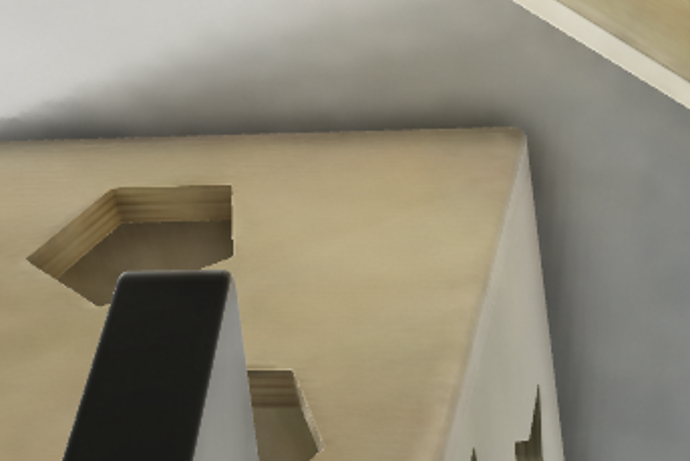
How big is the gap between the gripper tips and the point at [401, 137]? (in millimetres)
214 mm.
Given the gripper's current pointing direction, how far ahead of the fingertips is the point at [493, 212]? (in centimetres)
16 cm.
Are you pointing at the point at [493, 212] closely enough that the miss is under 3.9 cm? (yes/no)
No.
